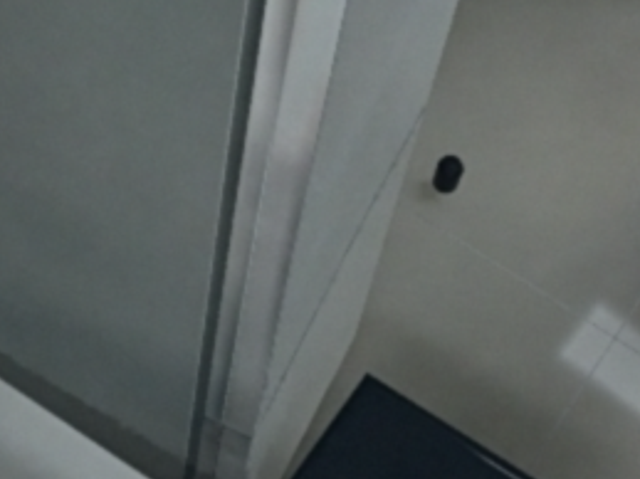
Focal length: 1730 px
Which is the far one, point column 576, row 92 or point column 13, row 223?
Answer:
point column 576, row 92
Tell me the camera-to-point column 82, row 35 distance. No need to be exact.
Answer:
4 feet
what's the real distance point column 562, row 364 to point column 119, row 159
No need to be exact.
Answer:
4 feet
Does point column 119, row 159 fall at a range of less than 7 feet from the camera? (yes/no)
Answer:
yes
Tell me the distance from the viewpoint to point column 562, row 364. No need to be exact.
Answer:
9 feet
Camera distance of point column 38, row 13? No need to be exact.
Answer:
4 feet
